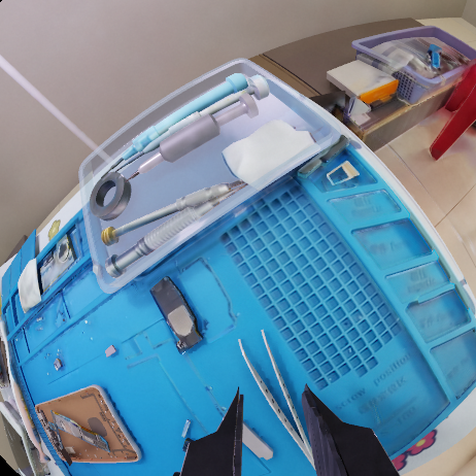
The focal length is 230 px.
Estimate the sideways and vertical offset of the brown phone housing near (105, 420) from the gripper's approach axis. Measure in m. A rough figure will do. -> 0.13 to the left, 0.10 down
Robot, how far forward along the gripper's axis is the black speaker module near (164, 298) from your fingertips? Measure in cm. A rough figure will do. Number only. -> 7
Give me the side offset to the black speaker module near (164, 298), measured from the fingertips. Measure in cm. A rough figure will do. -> 6 to the left
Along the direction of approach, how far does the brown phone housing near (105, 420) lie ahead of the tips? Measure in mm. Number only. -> 44
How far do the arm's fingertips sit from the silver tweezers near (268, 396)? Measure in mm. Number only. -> 48
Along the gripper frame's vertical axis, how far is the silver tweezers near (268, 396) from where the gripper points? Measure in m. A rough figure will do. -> 0.03 down
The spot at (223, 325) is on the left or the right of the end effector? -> left
